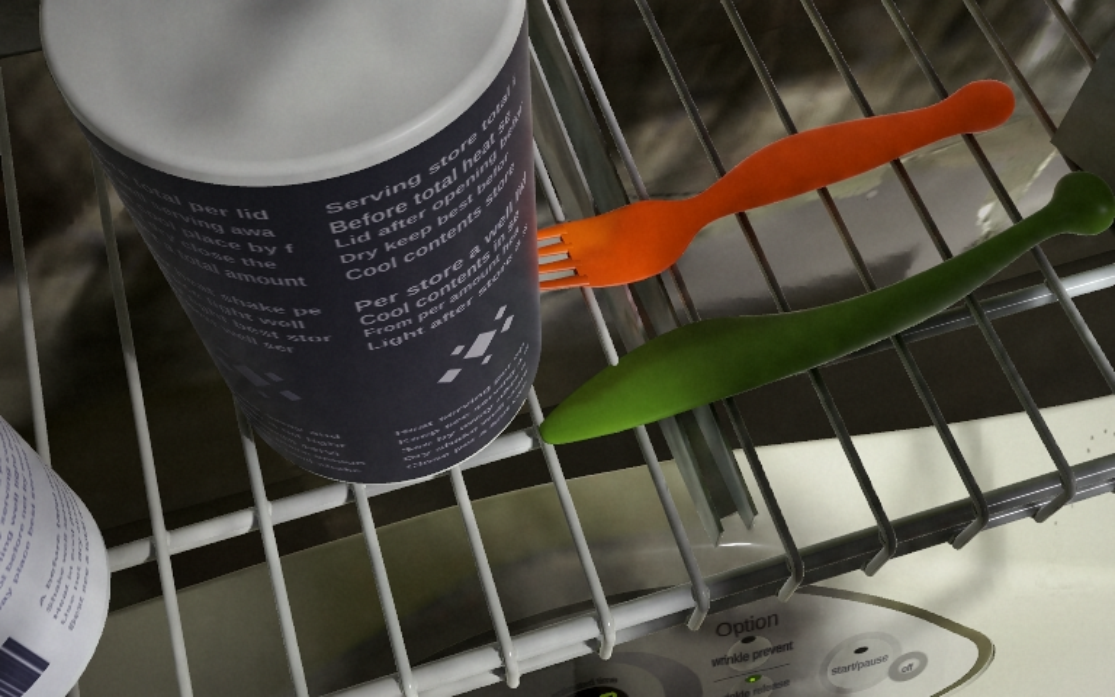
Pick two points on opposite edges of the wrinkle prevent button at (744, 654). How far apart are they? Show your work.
True span ≈ 2.0 cm
Edges: (728, 663), (770, 642)
Apparent span = √((770 − 728)² + (663 − 642)²) = 47 px
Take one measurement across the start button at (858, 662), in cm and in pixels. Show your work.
True span ≈ 3.0 cm
Edges: (828, 678), (891, 647)
Apparent span = √((891 − 828)² + (678 − 647)²) = 70 px
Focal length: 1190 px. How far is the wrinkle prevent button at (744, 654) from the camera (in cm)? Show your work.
Depth = focal length × true span ÷ apparent span = 1190 × 2.0 ÷ 47 = 50.6 cm
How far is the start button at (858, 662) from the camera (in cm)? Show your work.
Depth = focal length × true span ÷ apparent span = 1190 × 3.0 ÷ 70 = 51.0 cm
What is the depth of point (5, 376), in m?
0.699
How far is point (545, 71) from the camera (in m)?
0.423
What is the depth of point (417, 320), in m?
0.236
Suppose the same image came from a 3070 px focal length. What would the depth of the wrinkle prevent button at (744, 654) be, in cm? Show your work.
Depth = focal length × true span ÷ apparent span = 3070 × 2.0 ÷ 47 = 130.6 cm
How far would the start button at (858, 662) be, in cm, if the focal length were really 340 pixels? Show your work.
Depth = focal length × true span ÷ apparent span = 340 × 3.0 ÷ 70 = 14.6 cm
